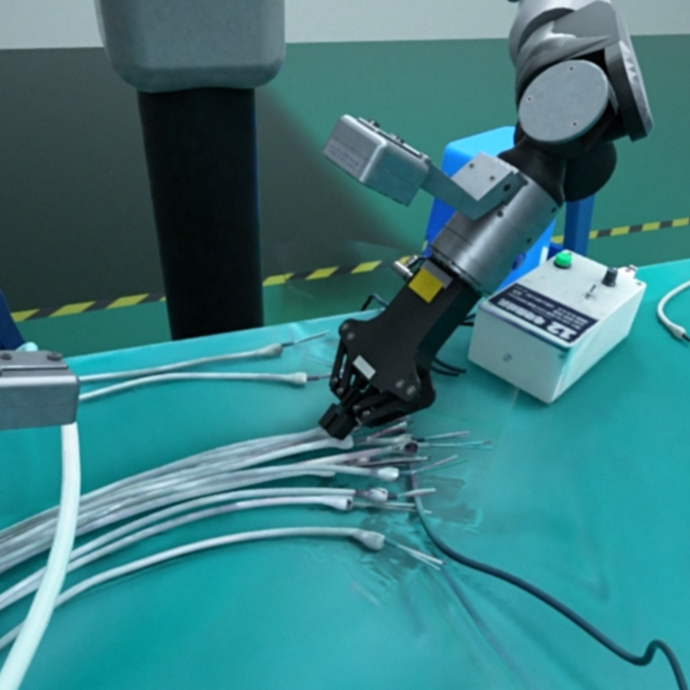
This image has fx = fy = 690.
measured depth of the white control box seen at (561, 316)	59.1 centimetres
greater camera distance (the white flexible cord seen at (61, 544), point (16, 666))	The white flexible cord seen at (61, 544)
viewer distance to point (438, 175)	39.7 centimetres
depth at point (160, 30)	68.5 centimetres
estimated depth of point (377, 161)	35.8 centimetres
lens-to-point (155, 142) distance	78.8 centimetres
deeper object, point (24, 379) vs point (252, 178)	Point (252, 178)
